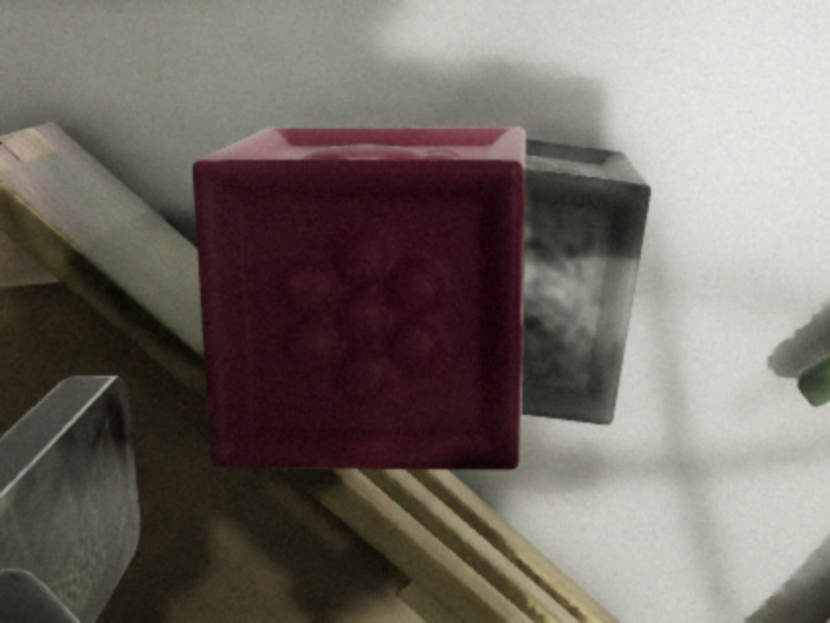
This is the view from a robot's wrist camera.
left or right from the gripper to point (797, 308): right
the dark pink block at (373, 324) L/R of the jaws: left
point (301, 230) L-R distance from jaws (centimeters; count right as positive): -3.3
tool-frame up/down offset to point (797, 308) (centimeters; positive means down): 2.8
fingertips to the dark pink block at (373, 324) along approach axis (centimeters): 4.8
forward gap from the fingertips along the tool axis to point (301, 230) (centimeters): 5.0
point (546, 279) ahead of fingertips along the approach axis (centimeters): 10.2
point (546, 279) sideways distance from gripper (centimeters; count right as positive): 1.0
